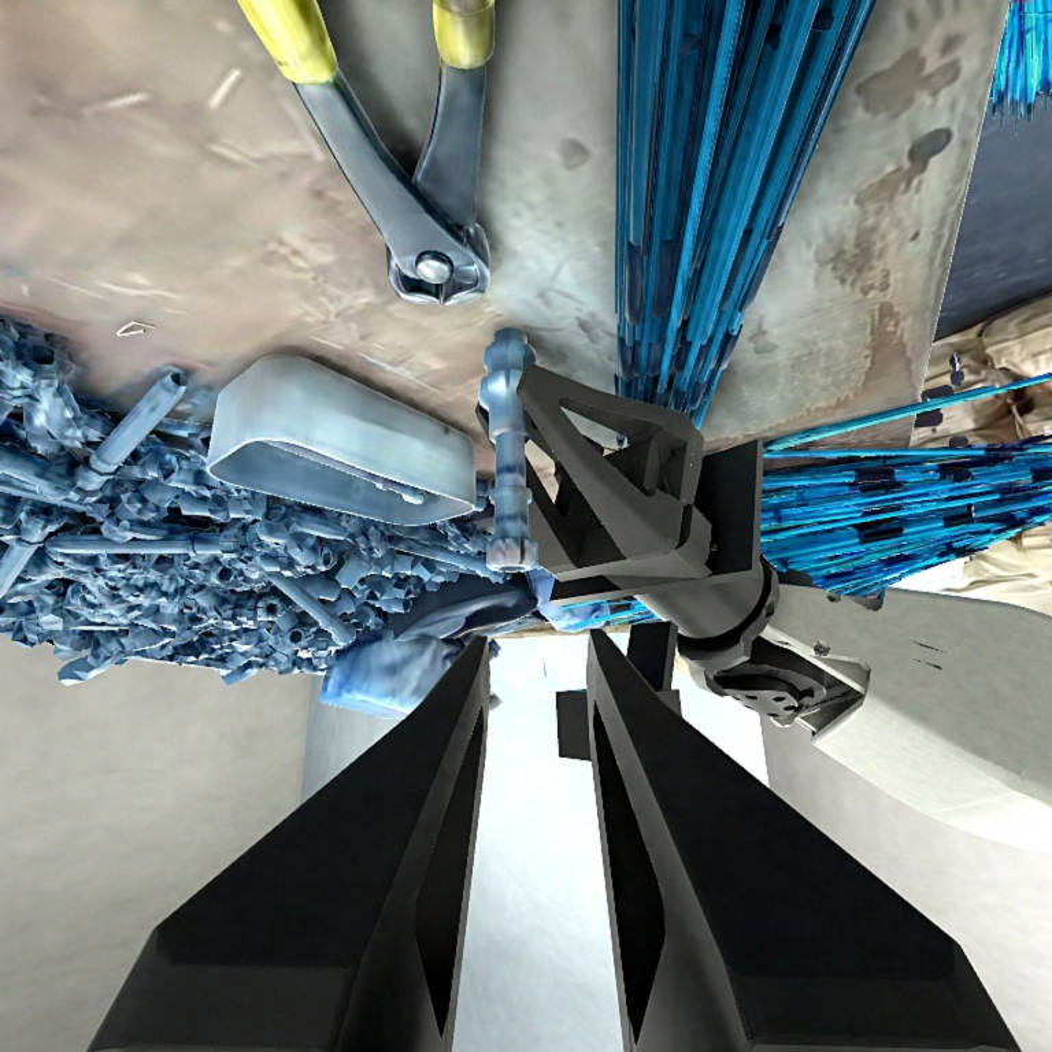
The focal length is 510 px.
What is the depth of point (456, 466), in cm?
25.9
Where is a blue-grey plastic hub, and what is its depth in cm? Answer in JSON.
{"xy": [495, 389], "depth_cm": 18.2}
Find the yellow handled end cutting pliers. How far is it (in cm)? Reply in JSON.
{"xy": [430, 233], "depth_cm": 13.4}
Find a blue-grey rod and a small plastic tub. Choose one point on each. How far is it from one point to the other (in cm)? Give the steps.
Blue-grey rod: pixel (510, 503), depth ≈ 17.4 cm
Small plastic tub: pixel (329, 415), depth ≈ 20.5 cm
Gap across the image ≈ 8.2 cm
Depth gap = 20.5 − 17.4 = 3.1 cm
Distance = √(gap across the image² + depth gap²) = √(8.2² + 3.1²) = 8.8 cm
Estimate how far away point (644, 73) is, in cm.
10.0
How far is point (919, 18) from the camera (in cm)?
10.3
